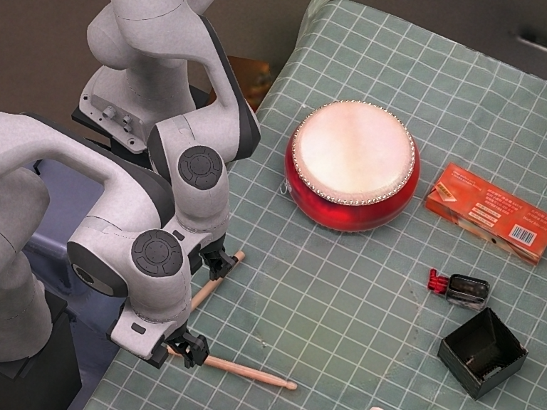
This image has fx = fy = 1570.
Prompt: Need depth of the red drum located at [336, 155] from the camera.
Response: About 2.79 meters.

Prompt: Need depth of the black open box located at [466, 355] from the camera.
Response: About 2.75 meters.

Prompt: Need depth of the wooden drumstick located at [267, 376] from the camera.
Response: About 2.70 meters.

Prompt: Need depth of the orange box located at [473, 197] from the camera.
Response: About 2.86 meters.

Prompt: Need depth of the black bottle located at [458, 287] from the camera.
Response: About 2.77 meters.

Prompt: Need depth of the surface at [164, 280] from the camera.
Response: About 2.11 meters.

